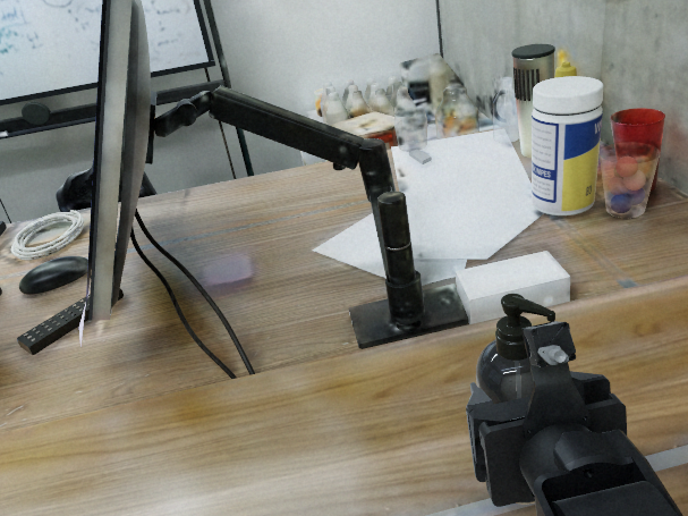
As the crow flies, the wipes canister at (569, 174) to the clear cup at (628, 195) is 9.7 centimetres.
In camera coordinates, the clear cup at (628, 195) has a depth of 99.3 centimetres.
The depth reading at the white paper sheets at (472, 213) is 111.3 centimetres.
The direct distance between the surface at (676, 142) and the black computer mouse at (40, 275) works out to 113.5 centimetres.
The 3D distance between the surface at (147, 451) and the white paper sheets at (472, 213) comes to 67.5 centimetres.
